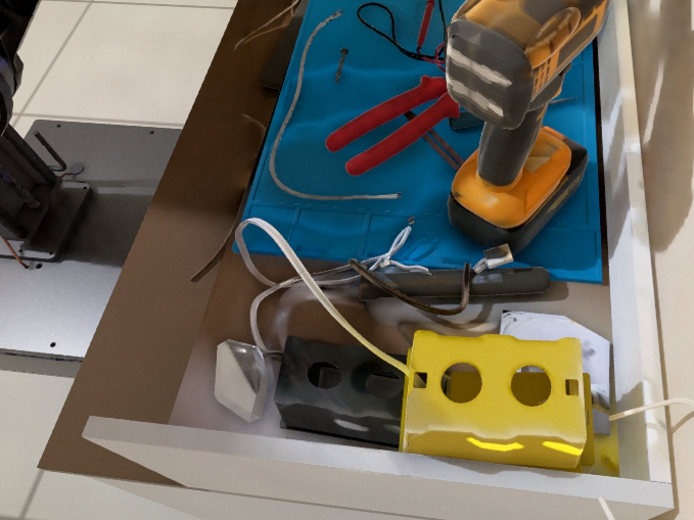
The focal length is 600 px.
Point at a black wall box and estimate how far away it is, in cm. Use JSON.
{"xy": [347, 409], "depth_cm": 37.8}
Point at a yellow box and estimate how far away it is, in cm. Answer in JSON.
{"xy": [490, 416], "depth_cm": 32.6}
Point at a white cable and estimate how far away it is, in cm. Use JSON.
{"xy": [239, 231], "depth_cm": 41.7}
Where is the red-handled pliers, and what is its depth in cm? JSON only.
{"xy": [380, 114], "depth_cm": 55.2}
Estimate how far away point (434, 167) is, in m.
0.541
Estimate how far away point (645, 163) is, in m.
0.459
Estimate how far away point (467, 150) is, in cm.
54.9
